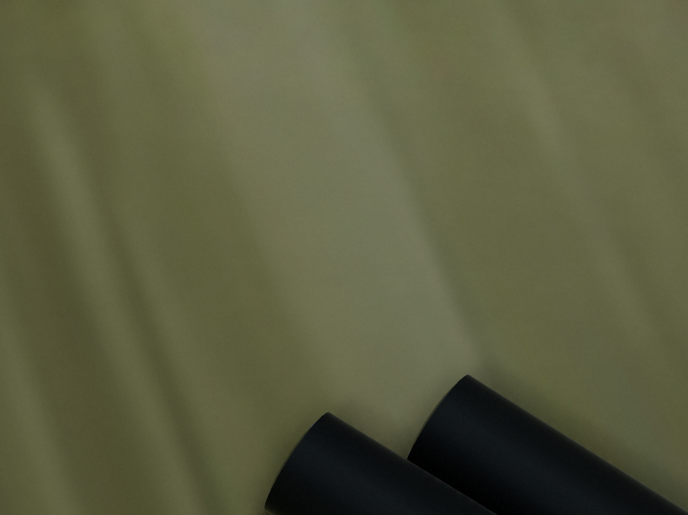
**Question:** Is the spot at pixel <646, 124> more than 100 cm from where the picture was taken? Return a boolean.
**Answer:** False

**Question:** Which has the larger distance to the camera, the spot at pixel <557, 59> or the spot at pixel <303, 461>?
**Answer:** The spot at pixel <557, 59>

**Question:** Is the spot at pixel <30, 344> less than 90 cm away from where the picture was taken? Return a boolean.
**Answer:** True

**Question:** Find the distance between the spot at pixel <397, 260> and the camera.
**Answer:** 59.8 cm

